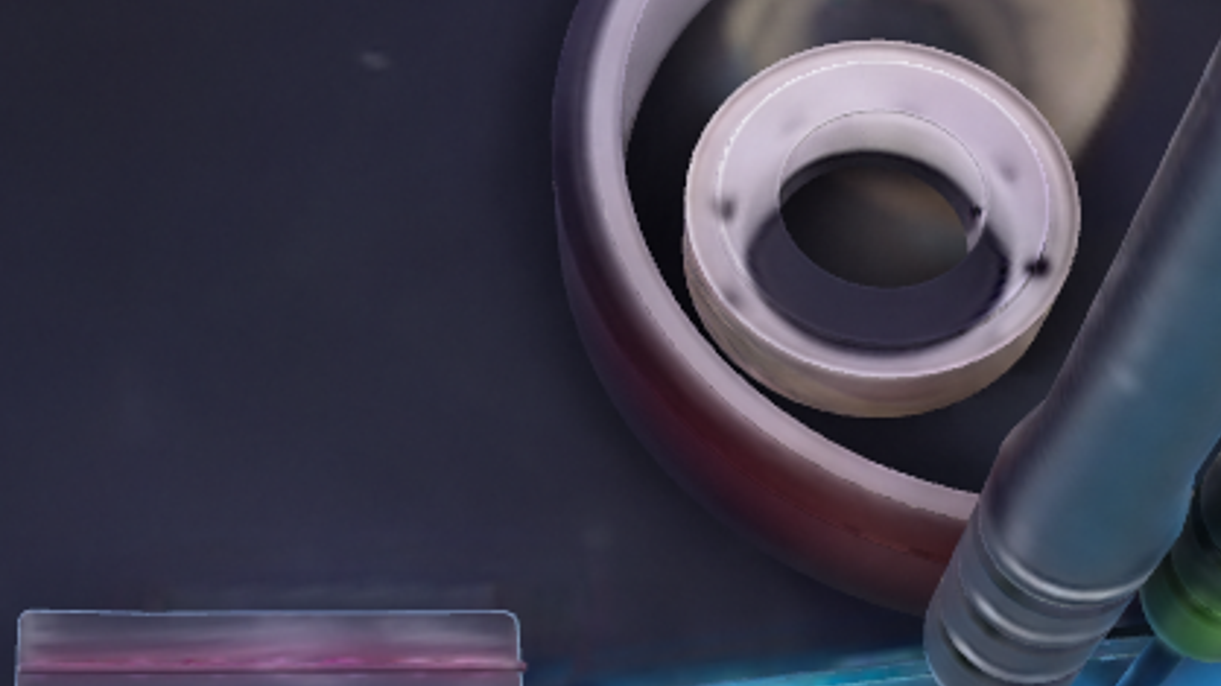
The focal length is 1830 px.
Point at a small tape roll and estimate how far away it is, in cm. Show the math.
Pixel: (1038, 220)
Edge pixels: (683, 229), (1080, 229)
Size in pixels = 1080 − 683 = 397 px
Physical size ≈ 3.7 cm
Distance = focal length × physical size ÷ size in pixels = 1830 × 3.7 ÷ 397 = 17.1 cm
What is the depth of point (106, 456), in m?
0.178
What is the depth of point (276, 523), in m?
0.175
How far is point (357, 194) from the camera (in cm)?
18.9
